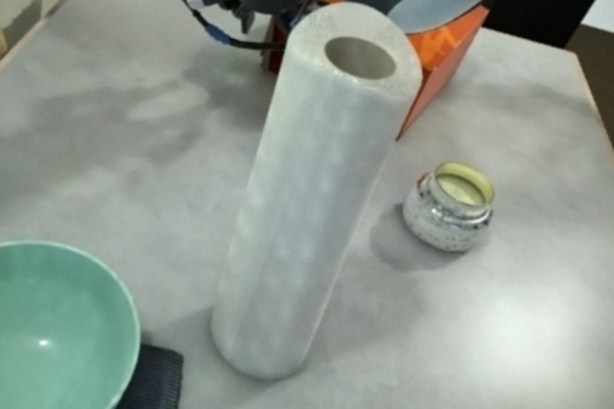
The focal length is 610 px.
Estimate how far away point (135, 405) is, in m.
0.434
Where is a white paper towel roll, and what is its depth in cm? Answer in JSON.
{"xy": [344, 79], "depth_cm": 29.3}
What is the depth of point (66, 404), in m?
0.419
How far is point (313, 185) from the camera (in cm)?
33.8
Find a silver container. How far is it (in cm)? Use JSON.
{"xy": [446, 202], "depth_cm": 57.7}
